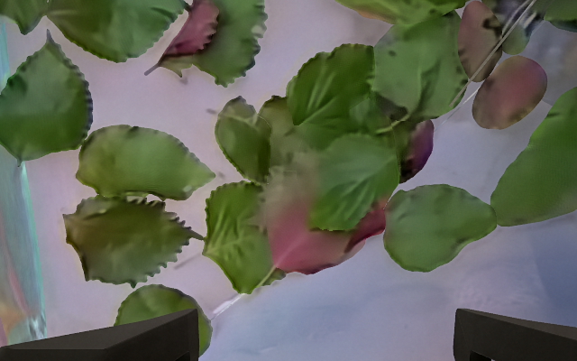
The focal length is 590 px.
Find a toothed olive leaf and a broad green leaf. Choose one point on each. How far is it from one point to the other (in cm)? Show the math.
Toothed olive leaf: pixel (152, 237), depth: about 37.9 cm
Broad green leaf: pixel (59, 89), depth: about 37.1 cm
Difference in the image plane: about 11.0 cm
Depth difference = 37.9 - 37.1 = 0.8 cm
Straight-line distance = sqrt(difference in the image plane^2 + depth difference^2) = sqrt(11.0^2 + 0.8^2) = 11.0 cm
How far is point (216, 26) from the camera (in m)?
0.396
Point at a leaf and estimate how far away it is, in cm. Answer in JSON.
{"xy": [220, 35], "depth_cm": 39.3}
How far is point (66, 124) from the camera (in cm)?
36.9
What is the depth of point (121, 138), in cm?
37.8
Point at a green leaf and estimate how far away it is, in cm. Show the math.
Position in the image: (156, 152)
Edge pixels: (78, 158), (208, 167)
Span in the image = sqrt((208 - 78)^2 + (167 - 158)^2) = 130 px
Physical span: about 8.1 cm
Depth = focal length * physical span / span in the image = 590 * 8.1 / 130 = 36.8 cm
